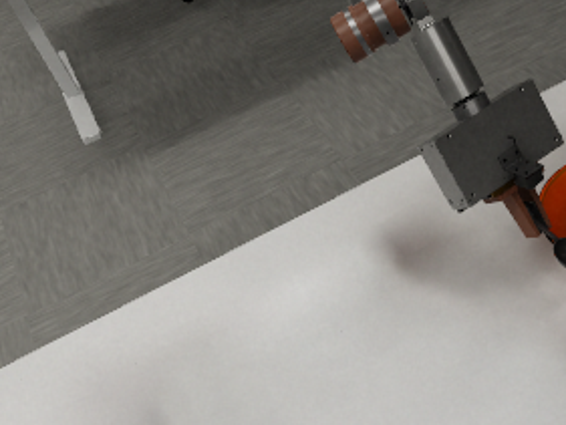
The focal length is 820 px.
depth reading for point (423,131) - 2.45 m
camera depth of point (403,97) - 2.59 m
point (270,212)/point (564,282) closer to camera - point (564,282)
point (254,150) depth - 2.61 m
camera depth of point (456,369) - 0.95 m
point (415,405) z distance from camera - 0.93 m
